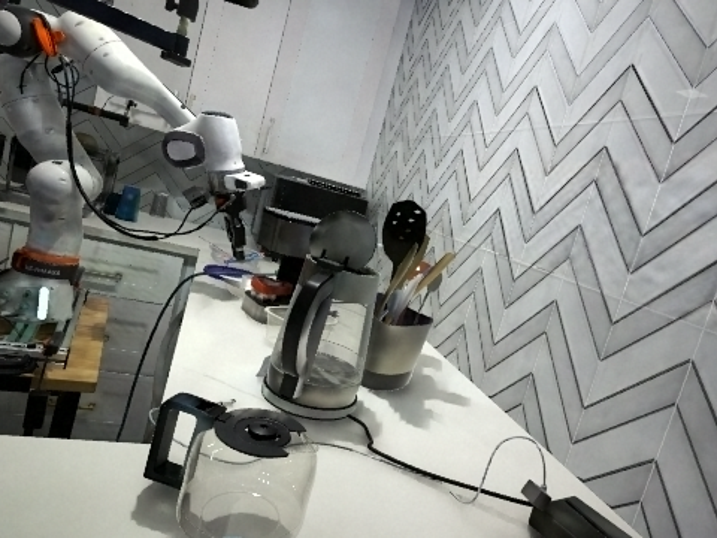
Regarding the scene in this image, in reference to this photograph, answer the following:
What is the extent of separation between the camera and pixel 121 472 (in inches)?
21.42

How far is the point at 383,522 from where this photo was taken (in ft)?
1.84

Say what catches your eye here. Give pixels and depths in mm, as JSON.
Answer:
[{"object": "large wooden spoon", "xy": [402, 271], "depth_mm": 855}, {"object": "clear glass container", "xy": [302, 359], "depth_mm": 717}, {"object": "power strip", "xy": [580, 519], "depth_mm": 606}, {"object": "coffee jar", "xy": [218, 475], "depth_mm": 453}]

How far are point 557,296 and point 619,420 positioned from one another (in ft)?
0.85

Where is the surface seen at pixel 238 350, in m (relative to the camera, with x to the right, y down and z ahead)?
(-0.226, 0.155, 0.970)

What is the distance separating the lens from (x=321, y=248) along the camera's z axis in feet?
2.51

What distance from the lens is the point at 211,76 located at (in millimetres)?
2050

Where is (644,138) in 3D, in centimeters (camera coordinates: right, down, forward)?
(47.7, -21.8, 79.3)

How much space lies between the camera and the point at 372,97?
87.16 inches

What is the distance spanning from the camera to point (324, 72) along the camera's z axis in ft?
7.04

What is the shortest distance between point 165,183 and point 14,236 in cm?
75.9

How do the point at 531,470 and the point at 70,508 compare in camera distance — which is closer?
the point at 70,508

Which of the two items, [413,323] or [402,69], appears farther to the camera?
[402,69]

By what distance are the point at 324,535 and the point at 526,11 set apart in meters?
1.28

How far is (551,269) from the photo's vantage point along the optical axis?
94.8 cm

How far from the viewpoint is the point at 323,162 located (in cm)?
222.0

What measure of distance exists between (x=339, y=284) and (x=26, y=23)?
0.92 m
